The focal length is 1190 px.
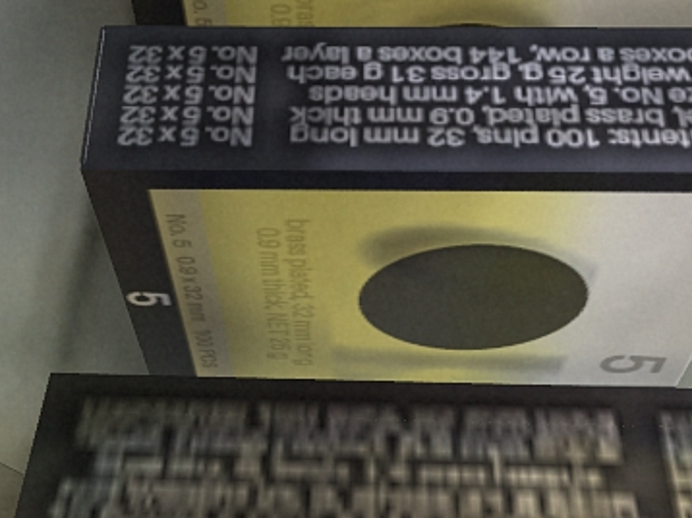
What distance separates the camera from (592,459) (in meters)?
0.09

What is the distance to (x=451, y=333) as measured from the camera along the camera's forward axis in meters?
0.14

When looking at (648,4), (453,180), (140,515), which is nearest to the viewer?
(140,515)

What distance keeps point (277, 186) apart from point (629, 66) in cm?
3.6

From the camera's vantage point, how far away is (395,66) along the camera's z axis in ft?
0.38

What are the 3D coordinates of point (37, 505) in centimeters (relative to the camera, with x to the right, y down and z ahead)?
(-2.4, 1.9, 9.0)

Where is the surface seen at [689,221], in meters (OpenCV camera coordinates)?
(0.033, -0.004, 0.117)

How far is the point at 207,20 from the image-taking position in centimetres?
13.6

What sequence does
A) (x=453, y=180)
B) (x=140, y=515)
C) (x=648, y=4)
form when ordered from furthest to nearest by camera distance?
(x=648, y=4) > (x=453, y=180) > (x=140, y=515)

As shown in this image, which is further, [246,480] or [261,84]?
[261,84]

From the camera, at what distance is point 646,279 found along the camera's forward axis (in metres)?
0.13

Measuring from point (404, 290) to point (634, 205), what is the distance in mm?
27

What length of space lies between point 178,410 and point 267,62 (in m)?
0.04

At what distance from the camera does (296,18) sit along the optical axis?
0.444ft

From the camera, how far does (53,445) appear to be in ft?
0.31

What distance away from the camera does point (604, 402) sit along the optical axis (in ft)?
0.32

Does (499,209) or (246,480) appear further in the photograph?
(499,209)

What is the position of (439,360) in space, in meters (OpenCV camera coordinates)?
(0.011, 0.012, 0.144)

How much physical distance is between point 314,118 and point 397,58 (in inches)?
0.43

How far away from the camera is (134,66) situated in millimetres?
116
